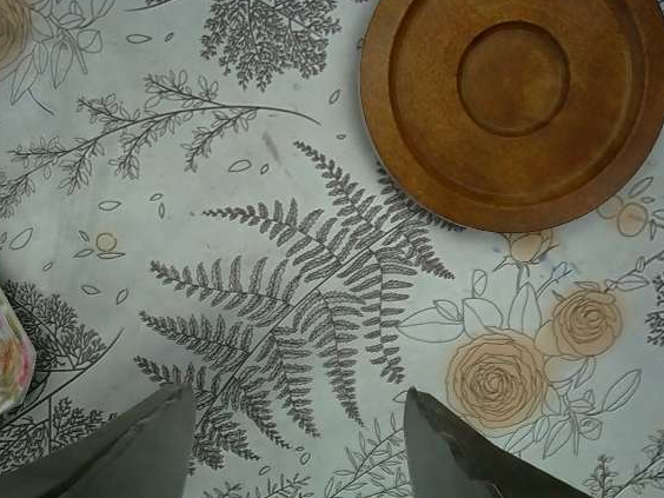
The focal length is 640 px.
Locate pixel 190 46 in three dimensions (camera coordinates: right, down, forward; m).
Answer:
(-0.052, -0.075, 0.235)

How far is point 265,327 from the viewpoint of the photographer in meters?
0.245

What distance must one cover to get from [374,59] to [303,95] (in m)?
0.030

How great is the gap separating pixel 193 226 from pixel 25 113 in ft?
0.247

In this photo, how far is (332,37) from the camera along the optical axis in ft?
0.772

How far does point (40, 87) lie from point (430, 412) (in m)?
0.192

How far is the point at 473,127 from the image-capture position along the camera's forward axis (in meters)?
0.231

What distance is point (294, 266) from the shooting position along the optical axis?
9.58 inches

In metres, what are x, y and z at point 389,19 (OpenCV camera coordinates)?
(0.020, -0.080, 0.223)

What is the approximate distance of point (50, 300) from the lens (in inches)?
9.59

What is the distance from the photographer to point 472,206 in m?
0.230

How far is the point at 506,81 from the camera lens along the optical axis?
0.759ft

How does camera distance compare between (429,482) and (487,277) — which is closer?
(429,482)

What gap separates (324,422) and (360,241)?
0.072 metres

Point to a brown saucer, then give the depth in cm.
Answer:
[583,48], 22.8 cm

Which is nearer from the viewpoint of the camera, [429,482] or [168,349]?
[429,482]

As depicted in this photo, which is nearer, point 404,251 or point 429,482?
point 429,482

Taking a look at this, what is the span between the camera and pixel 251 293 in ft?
0.801
